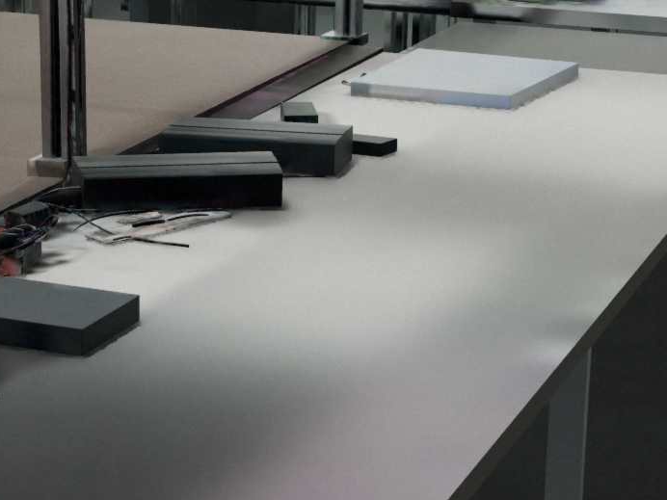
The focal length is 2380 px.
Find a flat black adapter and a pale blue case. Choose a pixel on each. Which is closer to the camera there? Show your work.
Flat black adapter: pixel (360, 146), depth ≈ 327.8 cm
Pale blue case: pixel (423, 73), depth ≈ 380.3 cm
Depths: 327.8 < 380.3
Answer: flat black adapter
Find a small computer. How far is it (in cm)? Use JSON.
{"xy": [18, 320], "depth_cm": 233.3}
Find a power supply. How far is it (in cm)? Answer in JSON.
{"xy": [257, 177], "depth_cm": 293.2}
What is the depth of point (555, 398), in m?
2.700
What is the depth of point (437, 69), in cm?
384.2
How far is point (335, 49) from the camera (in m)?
4.109
